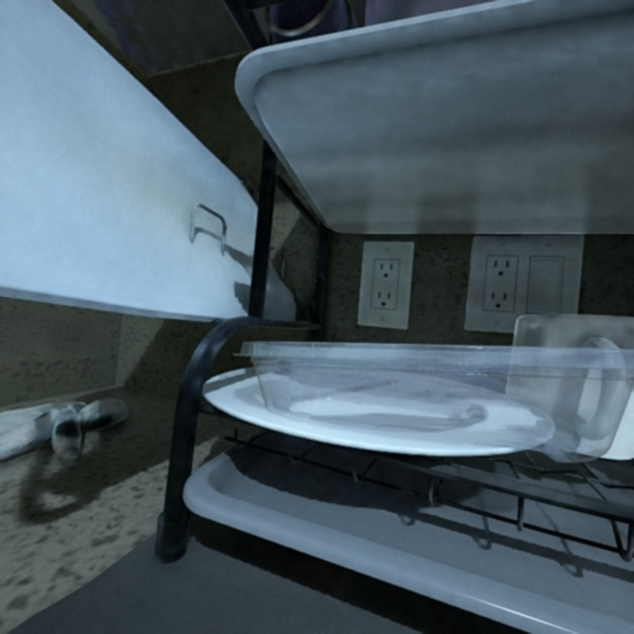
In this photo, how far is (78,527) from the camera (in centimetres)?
18.7

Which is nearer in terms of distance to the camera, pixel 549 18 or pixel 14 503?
pixel 549 18

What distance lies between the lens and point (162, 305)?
6.95 inches

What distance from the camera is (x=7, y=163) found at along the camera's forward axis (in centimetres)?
12.8

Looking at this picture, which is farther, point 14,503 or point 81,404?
point 81,404

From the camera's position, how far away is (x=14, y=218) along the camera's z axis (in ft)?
0.398

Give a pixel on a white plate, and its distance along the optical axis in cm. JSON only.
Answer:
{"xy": [234, 393], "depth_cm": 21.3}

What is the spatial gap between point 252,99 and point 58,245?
0.134m

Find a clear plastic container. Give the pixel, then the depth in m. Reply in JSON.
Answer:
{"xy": [368, 397], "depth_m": 0.146}

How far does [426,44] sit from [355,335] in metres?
0.307

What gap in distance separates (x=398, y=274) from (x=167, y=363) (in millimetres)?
407

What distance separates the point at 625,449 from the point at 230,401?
27.2 cm

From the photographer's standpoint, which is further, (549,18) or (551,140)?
(551,140)

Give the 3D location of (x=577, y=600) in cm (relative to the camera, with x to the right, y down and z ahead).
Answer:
(10.9, 11.9, 12.0)

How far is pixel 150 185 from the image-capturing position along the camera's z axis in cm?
21.6

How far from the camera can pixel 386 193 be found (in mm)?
255

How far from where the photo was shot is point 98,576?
5.89 inches

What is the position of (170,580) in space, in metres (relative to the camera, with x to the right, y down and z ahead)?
(-0.078, 0.140, 0.153)

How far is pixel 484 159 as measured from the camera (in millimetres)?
196
